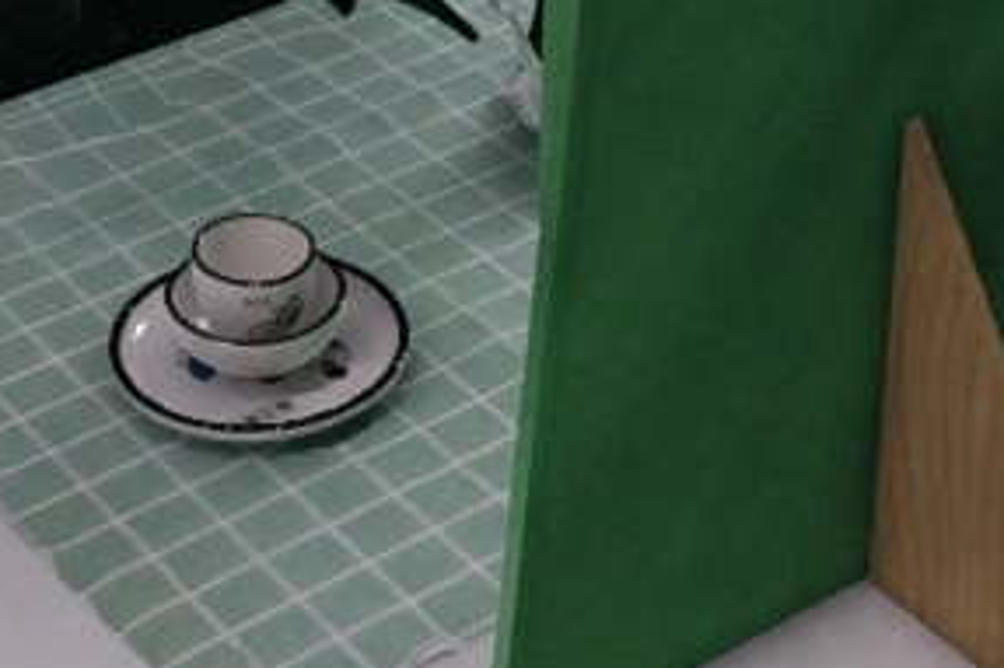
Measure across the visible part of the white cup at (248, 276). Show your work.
True span ~ 7.4 cm
Opposite edges: (192, 276), (314, 276)
Span in the image = 314 - 192 = 122 px
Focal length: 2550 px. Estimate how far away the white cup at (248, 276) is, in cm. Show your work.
Depth = focal length * true span / span in the image = 2550 * 7.4 / 122 = 154.7 cm
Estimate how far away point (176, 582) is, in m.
1.428
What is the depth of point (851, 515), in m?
1.381
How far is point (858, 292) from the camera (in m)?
1.305
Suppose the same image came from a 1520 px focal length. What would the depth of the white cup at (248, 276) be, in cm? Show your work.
Depth = focal length * true span / span in the image = 1520 * 7.4 / 122 = 92.2 cm
